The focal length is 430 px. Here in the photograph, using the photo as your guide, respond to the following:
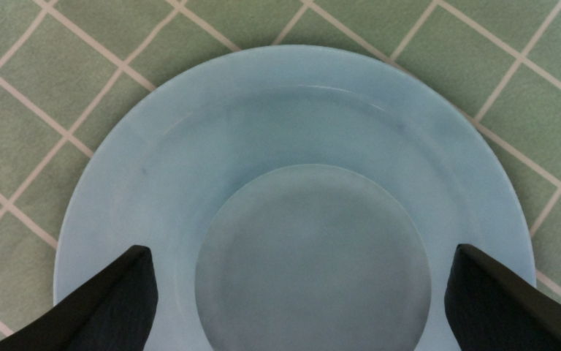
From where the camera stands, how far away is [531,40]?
0.200m

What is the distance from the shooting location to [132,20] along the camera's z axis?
199mm

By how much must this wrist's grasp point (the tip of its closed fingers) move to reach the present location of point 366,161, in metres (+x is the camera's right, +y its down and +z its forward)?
(0.031, -0.034, 0.057)

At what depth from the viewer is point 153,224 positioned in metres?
0.182

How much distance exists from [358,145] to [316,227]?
0.093 m

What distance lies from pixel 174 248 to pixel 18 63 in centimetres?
11.1

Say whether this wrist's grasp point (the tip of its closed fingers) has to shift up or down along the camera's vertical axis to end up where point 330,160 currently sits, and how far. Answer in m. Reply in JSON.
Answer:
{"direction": "up", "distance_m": 0.034}

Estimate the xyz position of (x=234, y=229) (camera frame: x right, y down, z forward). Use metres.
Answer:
(-0.011, 0.013, 0.101)

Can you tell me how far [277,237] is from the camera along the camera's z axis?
0.102m

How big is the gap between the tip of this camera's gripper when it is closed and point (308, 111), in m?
0.082

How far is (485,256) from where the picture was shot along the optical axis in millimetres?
115

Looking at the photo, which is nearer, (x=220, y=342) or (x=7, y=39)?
(x=220, y=342)

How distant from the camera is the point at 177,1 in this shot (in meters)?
0.202

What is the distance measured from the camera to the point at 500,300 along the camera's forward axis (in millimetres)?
100

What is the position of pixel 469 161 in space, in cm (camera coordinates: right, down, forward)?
(7.8, -0.6, 17.8)

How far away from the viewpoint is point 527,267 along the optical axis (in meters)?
0.166

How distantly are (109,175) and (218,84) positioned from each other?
0.191 feet

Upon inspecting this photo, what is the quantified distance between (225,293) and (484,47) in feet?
0.555

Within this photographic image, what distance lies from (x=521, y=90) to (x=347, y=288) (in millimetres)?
149

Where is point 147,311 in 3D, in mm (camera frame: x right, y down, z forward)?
(-38, 38, 122)

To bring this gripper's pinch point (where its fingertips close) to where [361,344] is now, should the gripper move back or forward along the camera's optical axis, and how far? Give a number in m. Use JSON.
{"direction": "back", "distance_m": 0.031}

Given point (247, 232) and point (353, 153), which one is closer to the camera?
point (247, 232)

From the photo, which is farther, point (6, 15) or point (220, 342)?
point (6, 15)

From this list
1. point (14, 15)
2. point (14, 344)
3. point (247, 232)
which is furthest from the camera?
point (14, 15)

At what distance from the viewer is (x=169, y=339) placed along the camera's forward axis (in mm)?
176

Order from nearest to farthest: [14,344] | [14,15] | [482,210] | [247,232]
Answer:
[14,344], [247,232], [482,210], [14,15]
